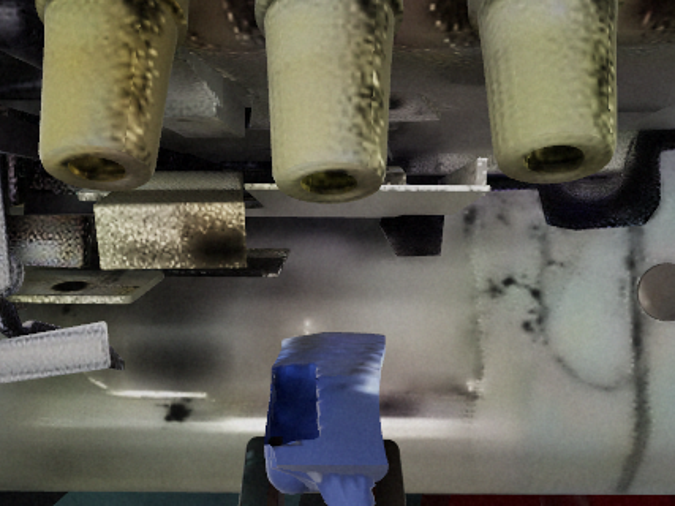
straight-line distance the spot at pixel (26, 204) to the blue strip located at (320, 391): 17.4 cm.
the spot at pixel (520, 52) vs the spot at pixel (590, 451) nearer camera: The spot at pixel (520, 52).
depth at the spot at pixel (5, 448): 34.0 cm.
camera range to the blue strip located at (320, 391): 11.6 cm.
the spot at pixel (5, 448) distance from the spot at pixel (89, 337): 17.7 cm.
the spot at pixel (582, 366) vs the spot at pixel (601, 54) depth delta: 22.6 cm.
